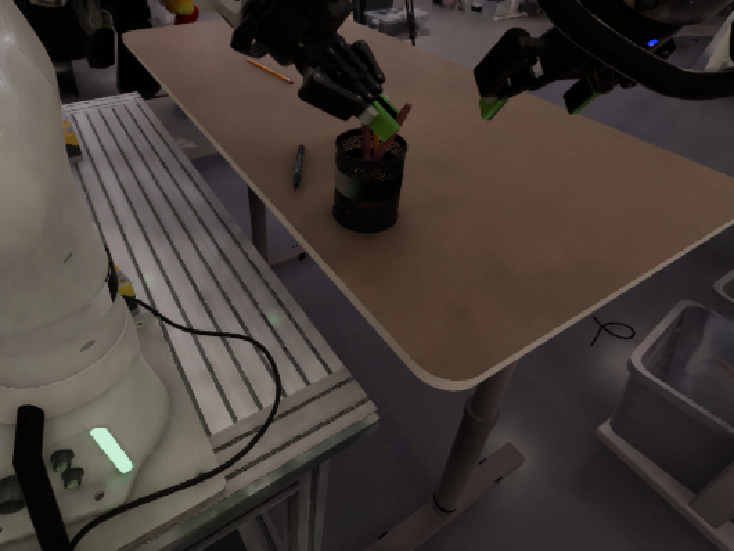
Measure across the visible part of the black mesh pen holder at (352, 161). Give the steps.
True size ≈ 7.7 cm
Opposite edges: (335, 176), (401, 185)
Size in the image = √((401 - 335)² + (185 - 176)²) = 67 px
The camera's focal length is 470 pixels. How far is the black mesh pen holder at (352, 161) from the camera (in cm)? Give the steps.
Depth = focal length × true size / size in the image = 470 × 7.7 / 67 = 54.0 cm
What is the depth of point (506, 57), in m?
0.371
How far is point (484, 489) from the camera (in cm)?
113.7
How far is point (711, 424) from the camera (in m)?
1.015
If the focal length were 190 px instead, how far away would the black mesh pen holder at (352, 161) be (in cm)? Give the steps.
Depth = focal length × true size / size in the image = 190 × 7.7 / 67 = 21.8 cm
